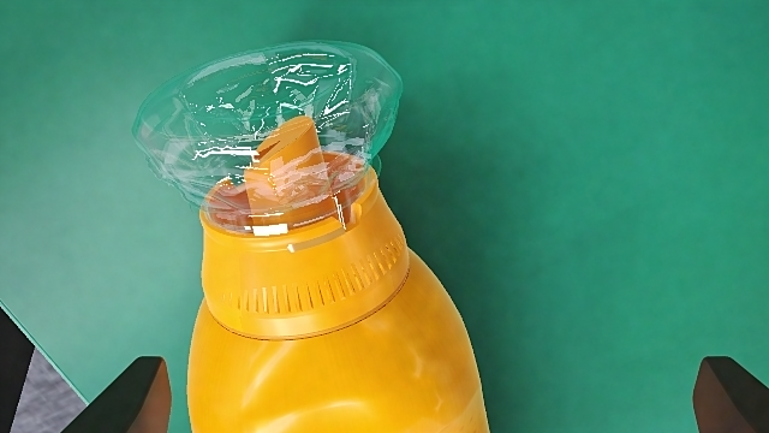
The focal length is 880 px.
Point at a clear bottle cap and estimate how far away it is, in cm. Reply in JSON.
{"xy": [246, 164], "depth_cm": 18.8}
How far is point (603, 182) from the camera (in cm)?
28.4
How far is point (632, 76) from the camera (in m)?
0.268
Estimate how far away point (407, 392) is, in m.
0.222
